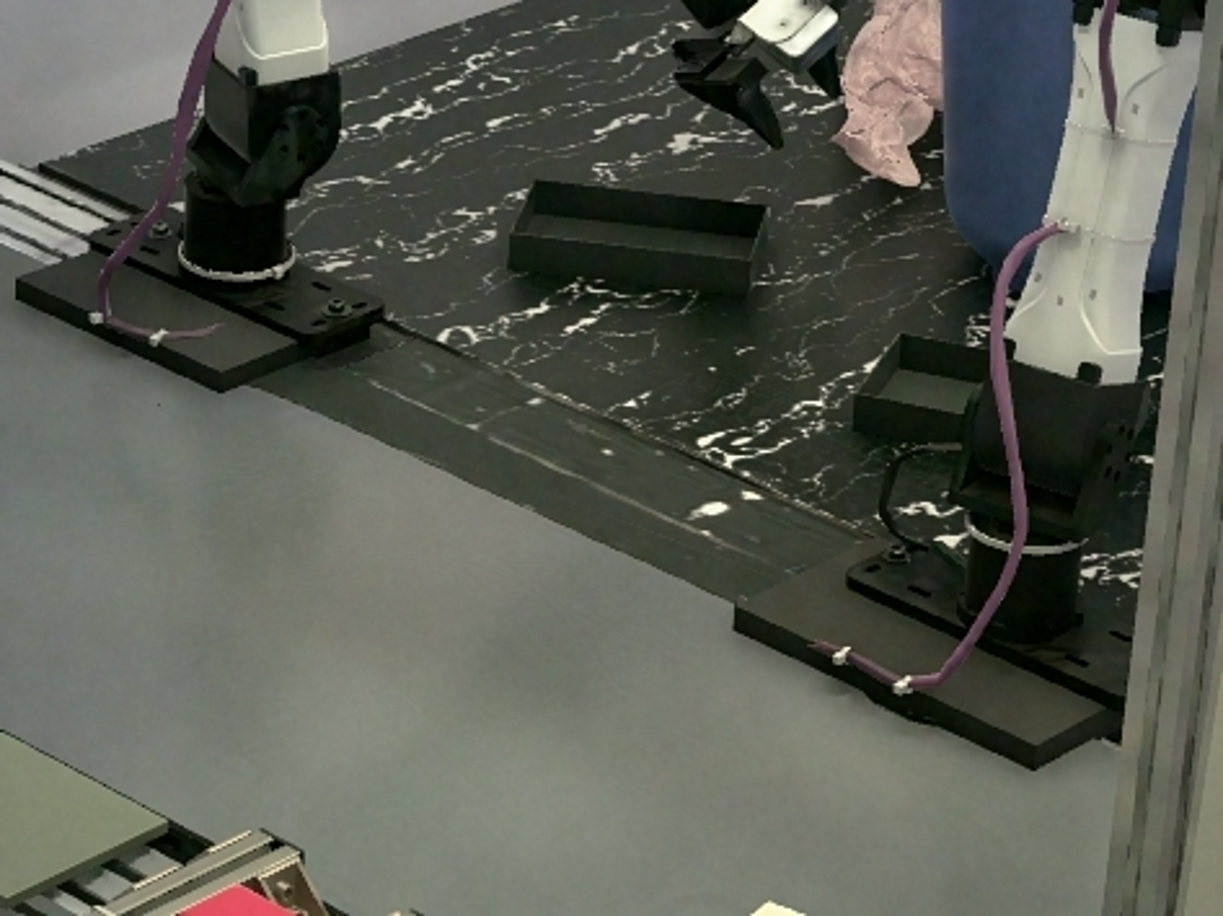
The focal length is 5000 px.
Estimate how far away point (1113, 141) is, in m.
2.649
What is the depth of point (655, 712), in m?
2.655
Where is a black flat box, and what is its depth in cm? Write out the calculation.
Location: (627, 249)
Opposite edges: (512, 223), (762, 251)
Span in pixels = √((762 − 512)² + (251 − 223)²) = 252 px
Real span ≈ 16.4 cm
Depth = focal length × real span ÷ span in pixels = 5000 × 16.4 ÷ 252 = 325.4 cm
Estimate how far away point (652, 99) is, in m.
3.433
